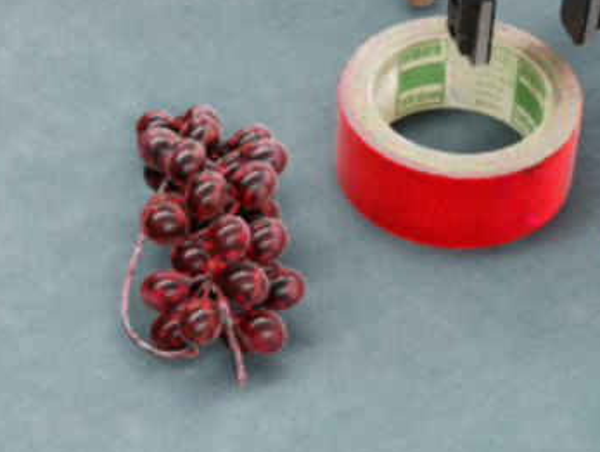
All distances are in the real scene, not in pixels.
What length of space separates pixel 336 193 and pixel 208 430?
0.146m

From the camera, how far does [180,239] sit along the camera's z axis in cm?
97.0

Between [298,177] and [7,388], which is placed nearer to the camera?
[7,388]

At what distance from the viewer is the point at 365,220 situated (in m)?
1.037

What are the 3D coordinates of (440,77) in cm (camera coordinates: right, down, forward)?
(6.2, -6.6, 107.6)

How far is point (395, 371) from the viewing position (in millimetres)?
976

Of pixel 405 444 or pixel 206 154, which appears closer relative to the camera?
pixel 405 444

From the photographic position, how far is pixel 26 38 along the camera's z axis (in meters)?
1.115

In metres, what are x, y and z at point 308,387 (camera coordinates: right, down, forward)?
(0.004, 0.065, 0.968)

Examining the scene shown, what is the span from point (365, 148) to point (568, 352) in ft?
0.394

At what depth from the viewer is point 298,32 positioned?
3.687 feet

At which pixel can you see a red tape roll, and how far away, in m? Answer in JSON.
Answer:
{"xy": [424, 70], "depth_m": 1.071}

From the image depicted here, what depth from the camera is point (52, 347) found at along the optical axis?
0.979 m

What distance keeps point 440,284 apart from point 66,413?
169 mm

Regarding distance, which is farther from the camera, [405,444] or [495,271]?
[495,271]

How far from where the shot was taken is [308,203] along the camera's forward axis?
1043mm

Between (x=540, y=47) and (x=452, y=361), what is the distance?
0.158 meters

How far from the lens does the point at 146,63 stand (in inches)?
43.52
